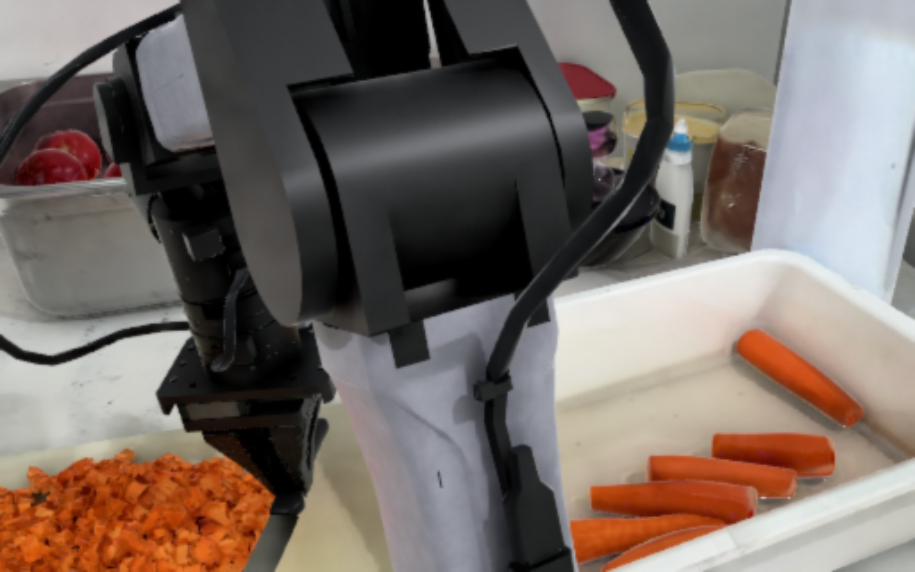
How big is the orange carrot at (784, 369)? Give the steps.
True span ~ 12.0 cm
Edges: (739, 339), (861, 420)
Span in pixels = sqrt((861 - 739)**2 + (420 - 339)**2) = 146 px
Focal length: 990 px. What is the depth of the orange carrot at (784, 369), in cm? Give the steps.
Depth = focal length * true span / span in pixels = 990 * 12.0 / 146 = 81.4 cm
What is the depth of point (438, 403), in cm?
27.2
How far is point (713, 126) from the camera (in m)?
1.076
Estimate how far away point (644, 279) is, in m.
0.811
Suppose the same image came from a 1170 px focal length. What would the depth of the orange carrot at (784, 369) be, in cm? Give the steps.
Depth = focal length * true span / span in pixels = 1170 * 12.0 / 146 = 96.2 cm
